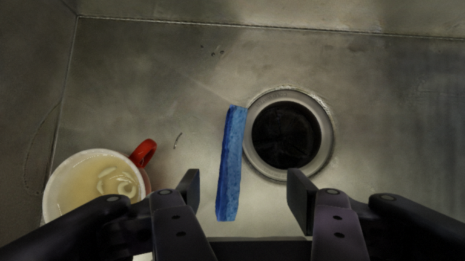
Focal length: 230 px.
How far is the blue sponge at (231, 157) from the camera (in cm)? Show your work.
Real size ~ 10.8 cm
Edge pixels: (225, 221), (236, 105)
Size in the image = sqrt((236 - 225)**2 + (221 - 105)**2) = 117 px
Distance from the camera = focal length * real size / size in the image = 230 * 10.8 / 117 = 21.2 cm
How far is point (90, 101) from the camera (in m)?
0.288
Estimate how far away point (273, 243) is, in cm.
6.4
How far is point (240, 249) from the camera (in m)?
0.061
